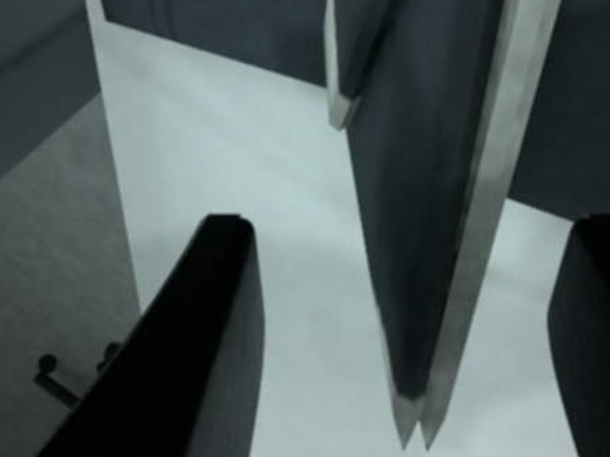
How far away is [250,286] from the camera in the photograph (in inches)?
3.27

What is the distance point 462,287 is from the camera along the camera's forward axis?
8.5 centimetres

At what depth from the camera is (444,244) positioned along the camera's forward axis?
0.08 m

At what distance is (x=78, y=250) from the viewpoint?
1754 mm

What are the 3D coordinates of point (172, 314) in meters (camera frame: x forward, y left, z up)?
(0.070, 0.013, -0.009)

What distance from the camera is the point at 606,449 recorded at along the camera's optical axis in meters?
0.08

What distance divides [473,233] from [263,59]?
0.286 feet

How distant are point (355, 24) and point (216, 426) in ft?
0.20

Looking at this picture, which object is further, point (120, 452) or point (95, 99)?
point (95, 99)

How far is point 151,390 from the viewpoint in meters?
0.06

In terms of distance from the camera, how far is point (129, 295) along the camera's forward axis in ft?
5.93

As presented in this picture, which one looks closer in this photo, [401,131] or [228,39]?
[401,131]

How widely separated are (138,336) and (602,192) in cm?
9.2

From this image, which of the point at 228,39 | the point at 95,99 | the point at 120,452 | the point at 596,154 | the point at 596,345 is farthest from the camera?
the point at 95,99

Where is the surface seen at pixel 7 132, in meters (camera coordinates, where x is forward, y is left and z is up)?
(0.240, 0.101, 0.033)

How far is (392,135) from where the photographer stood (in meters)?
0.10

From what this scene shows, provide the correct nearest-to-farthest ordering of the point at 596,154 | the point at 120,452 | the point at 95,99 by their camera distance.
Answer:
the point at 120,452, the point at 596,154, the point at 95,99

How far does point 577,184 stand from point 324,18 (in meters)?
0.06

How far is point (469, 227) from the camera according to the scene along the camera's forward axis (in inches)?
3.13

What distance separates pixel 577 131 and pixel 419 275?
2.08 inches

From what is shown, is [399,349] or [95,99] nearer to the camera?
[399,349]

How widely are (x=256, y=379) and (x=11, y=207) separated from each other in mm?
1802

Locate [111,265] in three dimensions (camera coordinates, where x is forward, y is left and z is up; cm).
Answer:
(174.0, 47.4, -9.0)
